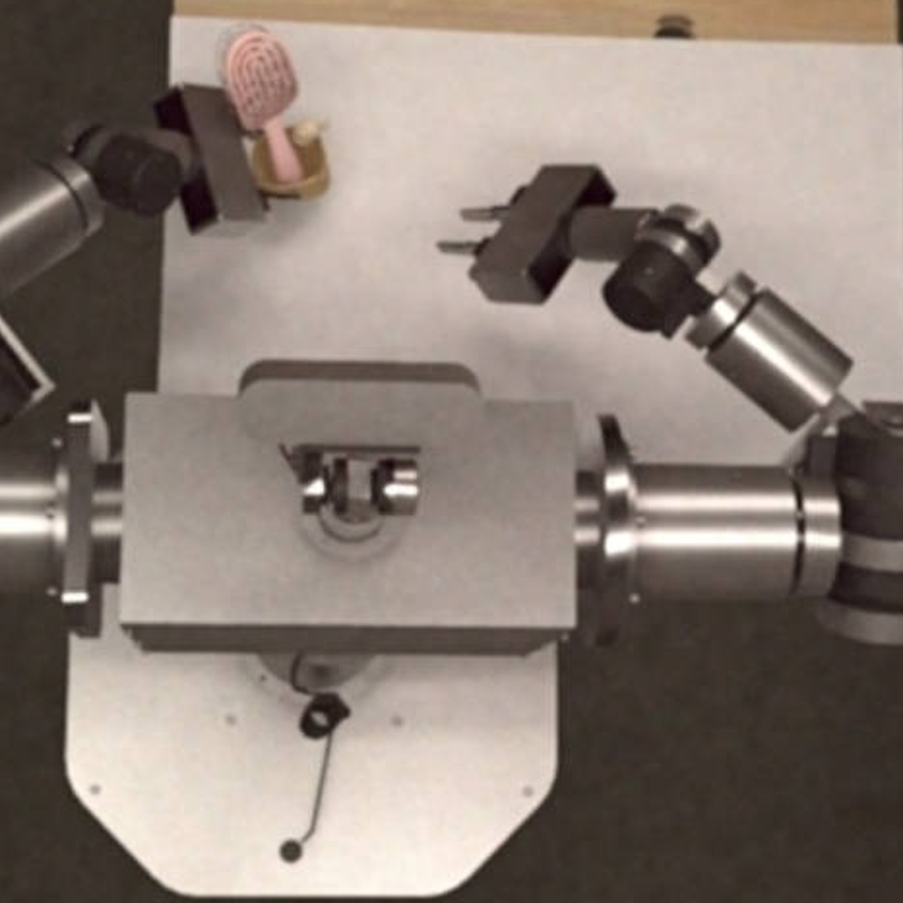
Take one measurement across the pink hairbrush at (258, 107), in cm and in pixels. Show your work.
Physical size ≈ 7.0 cm
Opposite edges: (233, 116), (298, 94)
Apparent size = √((298 - 233)² + (116 - 94)²) = 69 px
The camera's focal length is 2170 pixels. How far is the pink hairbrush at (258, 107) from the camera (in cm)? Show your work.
Distance from the camera = focal length · physical size / apparent size = 2170 · 7.0 / 69 = 220.1 cm
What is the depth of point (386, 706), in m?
2.55
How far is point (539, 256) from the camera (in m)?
2.02
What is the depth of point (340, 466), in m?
1.38
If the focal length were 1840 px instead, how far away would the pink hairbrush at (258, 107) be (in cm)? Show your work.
Distance from the camera = focal length · physical size / apparent size = 1840 · 7.0 / 69 = 186.7 cm
